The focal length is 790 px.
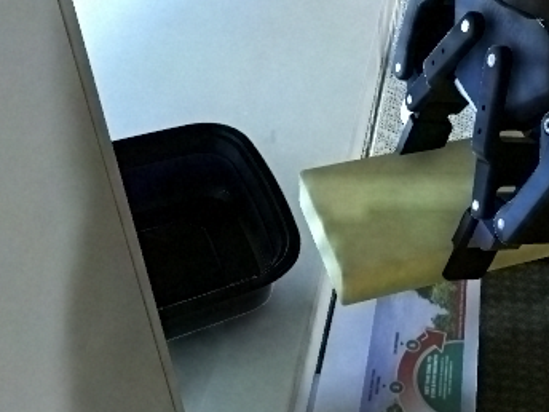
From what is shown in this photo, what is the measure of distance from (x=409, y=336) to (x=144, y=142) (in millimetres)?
275

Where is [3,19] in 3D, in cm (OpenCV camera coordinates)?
(-5.0, -3.5, 15.5)

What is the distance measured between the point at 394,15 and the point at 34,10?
0.91 metres

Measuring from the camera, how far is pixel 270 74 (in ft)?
2.07

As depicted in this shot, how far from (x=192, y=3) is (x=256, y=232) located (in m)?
0.31

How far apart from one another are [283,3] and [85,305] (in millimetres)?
552

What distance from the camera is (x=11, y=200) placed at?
6.43 inches

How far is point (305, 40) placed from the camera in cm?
66.4

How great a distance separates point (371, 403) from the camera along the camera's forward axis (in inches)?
23.51

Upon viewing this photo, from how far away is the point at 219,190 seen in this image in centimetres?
52.7

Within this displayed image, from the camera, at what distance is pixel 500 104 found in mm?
290

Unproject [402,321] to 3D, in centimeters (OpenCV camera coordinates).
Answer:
(10.8, 9.7, 65.1)

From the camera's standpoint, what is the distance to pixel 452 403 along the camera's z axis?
1.937 ft

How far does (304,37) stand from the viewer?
0.67m

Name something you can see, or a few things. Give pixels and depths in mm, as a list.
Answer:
- pale yellow sponge [394, 216]: 342 mm
